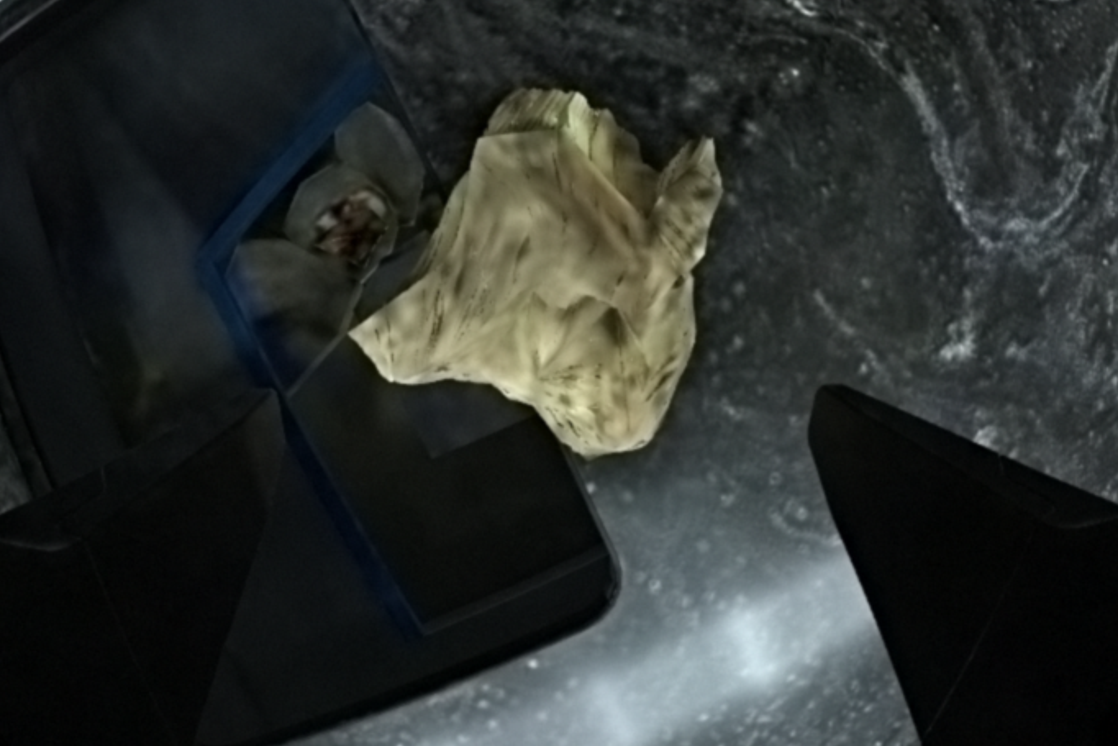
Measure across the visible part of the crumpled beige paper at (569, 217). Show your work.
True size ≈ 6.8 cm
Opposite edges: (500, 390), (612, 114)
Apparent size = √((612 - 500)² + (390 - 114)²) = 298 px
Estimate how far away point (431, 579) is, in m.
0.579
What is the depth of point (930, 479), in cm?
7.7
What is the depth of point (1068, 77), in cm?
17.1
